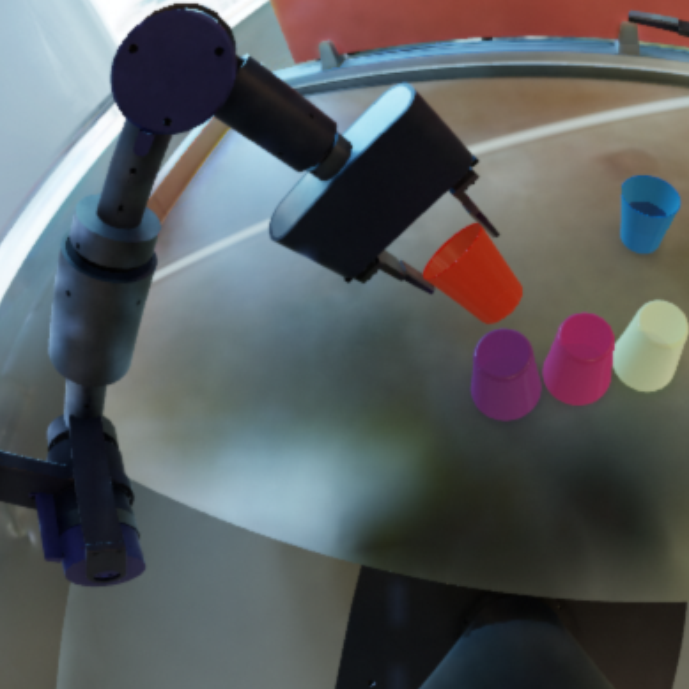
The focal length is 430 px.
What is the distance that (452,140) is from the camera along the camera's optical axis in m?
0.298

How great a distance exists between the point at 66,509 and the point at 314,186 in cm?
32.6

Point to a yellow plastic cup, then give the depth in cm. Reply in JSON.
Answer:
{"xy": [659, 340], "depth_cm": 32.8}

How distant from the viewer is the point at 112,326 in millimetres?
265

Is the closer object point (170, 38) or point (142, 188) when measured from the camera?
point (170, 38)

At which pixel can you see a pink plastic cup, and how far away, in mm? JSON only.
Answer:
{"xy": [594, 340], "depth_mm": 355}

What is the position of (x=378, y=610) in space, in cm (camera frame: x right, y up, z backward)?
(3.8, -46.4, -66.3)

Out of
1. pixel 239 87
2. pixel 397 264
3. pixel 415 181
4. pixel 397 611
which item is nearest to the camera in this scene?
pixel 239 87

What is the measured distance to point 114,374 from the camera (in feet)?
0.974

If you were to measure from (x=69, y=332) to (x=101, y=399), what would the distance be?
0.097 metres

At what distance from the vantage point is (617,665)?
18.27 inches

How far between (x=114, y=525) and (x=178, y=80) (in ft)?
0.964

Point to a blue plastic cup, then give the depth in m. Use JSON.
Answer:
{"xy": [640, 220], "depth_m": 0.409}

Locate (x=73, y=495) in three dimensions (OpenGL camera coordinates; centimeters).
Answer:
(-22.9, -12.2, -29.9)

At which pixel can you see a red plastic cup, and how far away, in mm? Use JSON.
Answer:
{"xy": [491, 277], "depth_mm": 390}

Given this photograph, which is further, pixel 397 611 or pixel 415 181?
pixel 397 611

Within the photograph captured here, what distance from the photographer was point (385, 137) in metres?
0.279

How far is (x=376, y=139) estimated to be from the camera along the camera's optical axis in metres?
0.279

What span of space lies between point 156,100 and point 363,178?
17.2cm

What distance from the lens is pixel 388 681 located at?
1.943ft

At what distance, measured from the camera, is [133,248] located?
0.242 m

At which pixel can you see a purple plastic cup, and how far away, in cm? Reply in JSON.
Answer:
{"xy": [495, 356], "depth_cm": 38.6}
